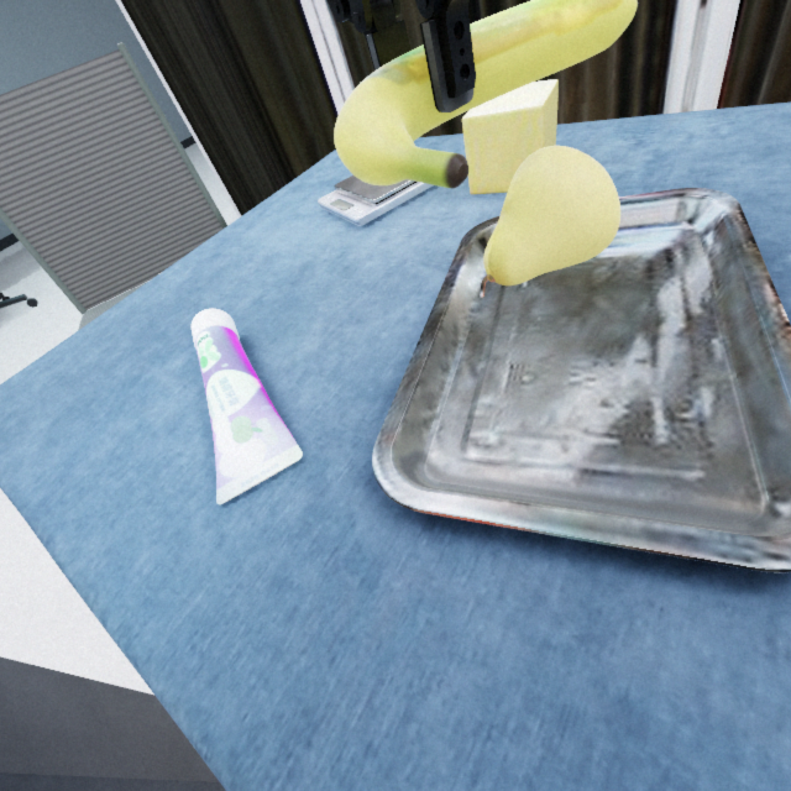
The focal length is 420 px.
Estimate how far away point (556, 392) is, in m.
0.227
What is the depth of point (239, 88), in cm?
86.2
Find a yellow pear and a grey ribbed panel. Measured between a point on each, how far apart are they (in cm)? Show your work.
Yellow pear: at (546, 225), depth ≈ 25.8 cm
Grey ribbed panel: at (97, 171), depth ≈ 112.5 cm
Offset across the image ≈ 104.2 cm
Depth offset = 112.5 - 25.8 = 86.7 cm
Total distance = sqrt(offset across the image^2 + depth offset^2) = sqrt(104.2^2 + 86.7^2) = 135.6 cm
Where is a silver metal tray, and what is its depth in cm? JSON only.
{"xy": [548, 427], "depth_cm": 21.3}
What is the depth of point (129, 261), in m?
1.229
